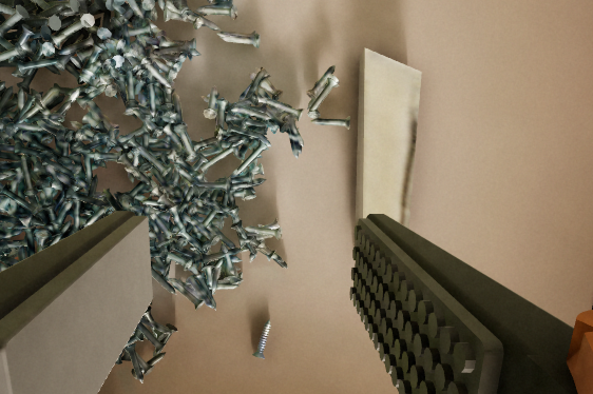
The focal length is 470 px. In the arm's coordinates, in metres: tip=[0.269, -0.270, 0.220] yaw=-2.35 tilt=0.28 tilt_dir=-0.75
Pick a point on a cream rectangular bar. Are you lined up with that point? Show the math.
Cream rectangular bar: pixel (388, 153)
Going straight down, the gripper lands at: (256, 255)
Error right in the image ~ 0.063 m
Error up in the image ~ 0.050 m
Image right, in the arm's axes = (cos(yaw), sin(yaw)) = (cos(-2.35), sin(-2.35)) = (-0.703, -0.711)
Image up, in the arm's axes = (-sin(yaw), cos(yaw)) = (0.711, -0.703)
Move = error right * image right + error up * image up = 0.063 * (-0.703, -0.711) + 0.050 * (0.711, -0.703) = (-0.009, -0.080) m
Goal = tip + move = (0.269, -0.270) + (-0.009, -0.080) = (0.260, -0.350) m
Distance to move = sqrt((-0.009)**2 + (-0.080)**2) = 0.081 m
Lined up (within 0.02 m)? 0.081 >= 0.02, so no
